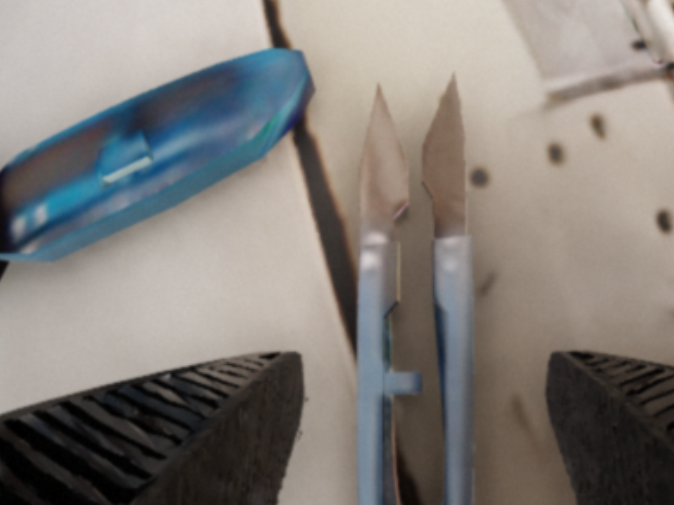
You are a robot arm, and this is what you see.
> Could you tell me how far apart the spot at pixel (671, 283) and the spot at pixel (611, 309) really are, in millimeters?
16 millimeters
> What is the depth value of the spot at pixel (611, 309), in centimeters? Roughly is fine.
10 centimeters
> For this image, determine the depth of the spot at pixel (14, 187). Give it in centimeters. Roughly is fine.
11 centimeters
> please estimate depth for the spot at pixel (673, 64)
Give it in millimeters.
107 millimeters
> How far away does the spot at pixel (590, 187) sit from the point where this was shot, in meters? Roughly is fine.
0.10 meters
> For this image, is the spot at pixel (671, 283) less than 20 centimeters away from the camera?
Yes
